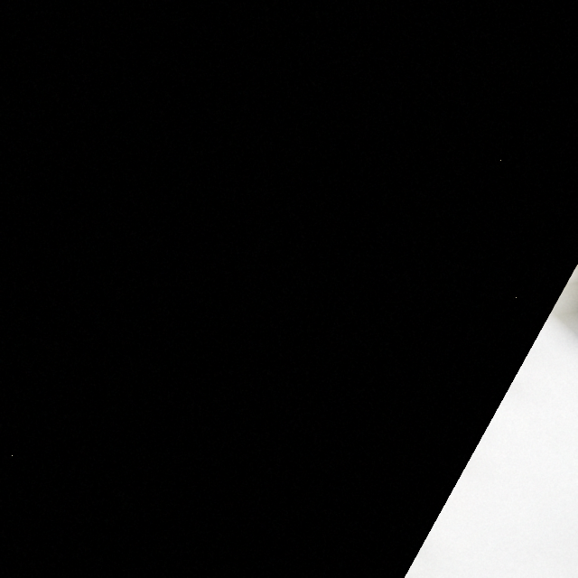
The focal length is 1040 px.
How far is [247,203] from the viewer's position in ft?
11.59

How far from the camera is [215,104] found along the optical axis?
3.41 meters

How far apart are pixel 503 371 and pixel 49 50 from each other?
220.7 centimetres

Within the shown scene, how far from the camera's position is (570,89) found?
13.521 ft

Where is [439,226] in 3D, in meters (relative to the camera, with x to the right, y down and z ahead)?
(0.571, -0.238, 3.935)

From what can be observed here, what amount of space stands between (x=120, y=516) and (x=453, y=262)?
156.7 centimetres

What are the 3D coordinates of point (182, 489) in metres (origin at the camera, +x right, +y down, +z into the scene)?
(-0.370, 0.701, 3.613)

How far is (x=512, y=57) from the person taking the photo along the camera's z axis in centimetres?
395.6

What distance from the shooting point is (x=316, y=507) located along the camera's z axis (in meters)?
3.90

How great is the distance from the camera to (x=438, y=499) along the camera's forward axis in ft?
13.71

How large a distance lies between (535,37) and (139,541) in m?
2.39

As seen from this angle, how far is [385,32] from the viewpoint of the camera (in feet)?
12.04

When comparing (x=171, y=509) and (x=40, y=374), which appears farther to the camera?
(x=171, y=509)

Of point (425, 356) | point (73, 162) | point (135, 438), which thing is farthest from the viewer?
point (425, 356)

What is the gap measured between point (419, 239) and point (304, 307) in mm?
536

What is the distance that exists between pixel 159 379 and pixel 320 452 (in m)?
0.73

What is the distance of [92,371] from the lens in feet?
11.07

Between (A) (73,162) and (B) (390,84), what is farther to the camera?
(B) (390,84)

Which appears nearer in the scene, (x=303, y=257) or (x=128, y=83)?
(x=128, y=83)

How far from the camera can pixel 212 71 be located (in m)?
3.38

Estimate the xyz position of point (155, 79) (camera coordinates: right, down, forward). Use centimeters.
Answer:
(-42.4, -66.6, 329.9)

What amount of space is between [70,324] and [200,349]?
18.40 inches

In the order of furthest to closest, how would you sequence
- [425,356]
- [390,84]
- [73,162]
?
[425,356] → [390,84] → [73,162]
